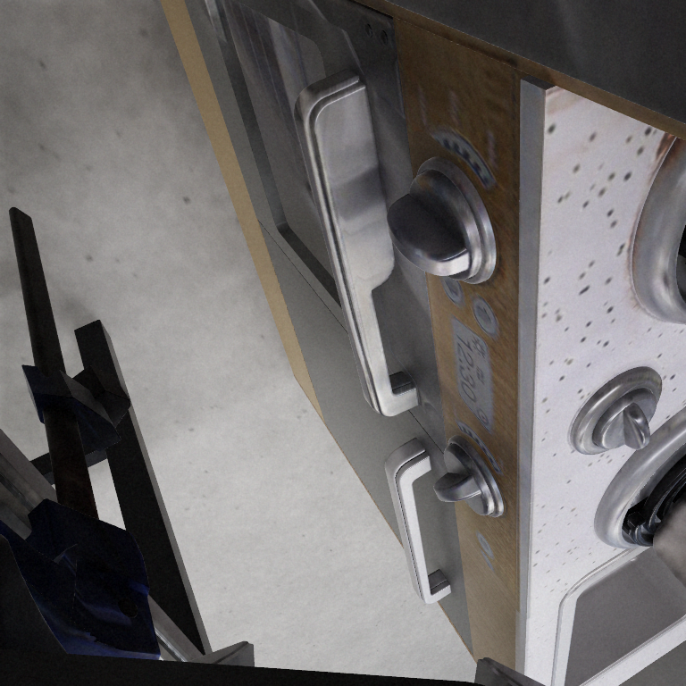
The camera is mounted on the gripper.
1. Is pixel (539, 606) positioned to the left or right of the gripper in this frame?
I'd say right.
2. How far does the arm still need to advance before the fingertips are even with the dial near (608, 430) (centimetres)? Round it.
Something like 15cm.
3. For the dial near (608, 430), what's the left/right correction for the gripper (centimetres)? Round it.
Just about 11cm to the right.
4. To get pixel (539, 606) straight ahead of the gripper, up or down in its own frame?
The gripper should go down.
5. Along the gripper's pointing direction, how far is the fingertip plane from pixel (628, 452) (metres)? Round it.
0.19m or so.
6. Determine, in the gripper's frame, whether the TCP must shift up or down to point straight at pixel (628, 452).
Go down.
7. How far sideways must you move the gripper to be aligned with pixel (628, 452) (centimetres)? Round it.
Probably 13cm to the right.
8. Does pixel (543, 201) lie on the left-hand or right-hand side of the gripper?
I'm going with right.
